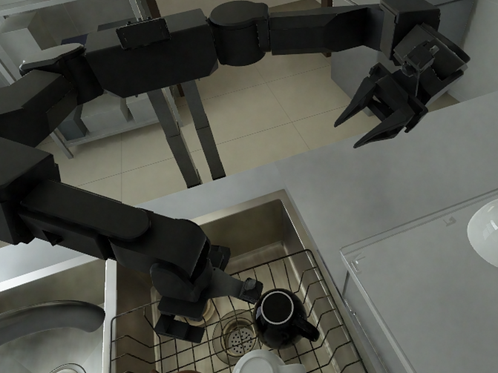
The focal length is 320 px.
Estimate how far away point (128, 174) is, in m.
2.102
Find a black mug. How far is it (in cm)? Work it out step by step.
Pixel: (279, 320)
Edge pixels: (264, 293), (294, 345)
Span in pixels = √((294 − 264)² + (345 − 293)²) = 60 px
Real span ≈ 10.5 cm
Distance = focal length × real span ÷ span in pixels = 320 × 10.5 ÷ 60 = 56.0 cm
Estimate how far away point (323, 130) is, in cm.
220.3
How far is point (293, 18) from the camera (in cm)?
71.3
